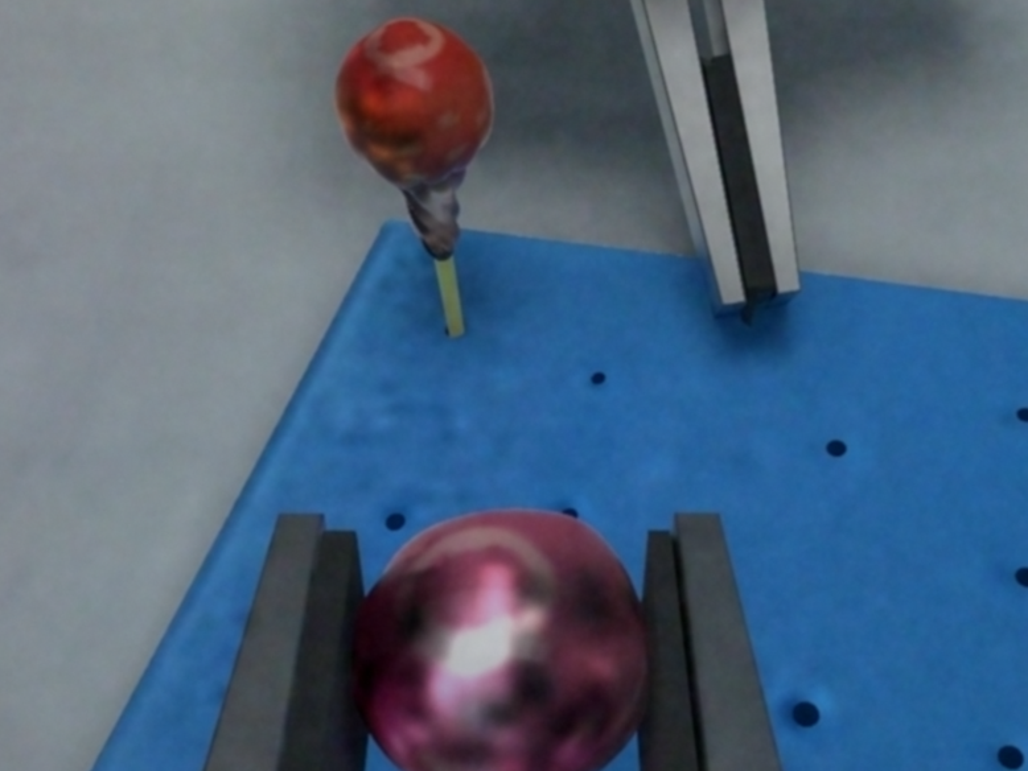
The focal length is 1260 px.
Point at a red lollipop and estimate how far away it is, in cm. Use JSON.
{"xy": [411, 70], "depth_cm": 18.8}
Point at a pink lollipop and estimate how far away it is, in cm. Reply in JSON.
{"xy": [508, 643], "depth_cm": 10.2}
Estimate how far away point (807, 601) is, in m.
0.193
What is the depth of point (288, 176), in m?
0.297
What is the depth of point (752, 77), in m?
0.210
